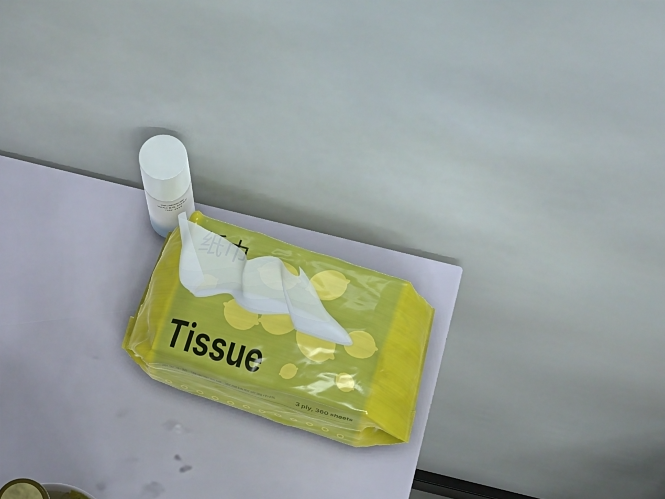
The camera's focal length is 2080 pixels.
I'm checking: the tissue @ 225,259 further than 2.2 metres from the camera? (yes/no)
no

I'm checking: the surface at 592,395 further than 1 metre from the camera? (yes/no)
yes

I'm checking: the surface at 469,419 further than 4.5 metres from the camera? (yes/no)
no

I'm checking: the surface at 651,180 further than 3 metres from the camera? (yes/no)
no

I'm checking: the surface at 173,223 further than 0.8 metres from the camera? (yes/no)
yes

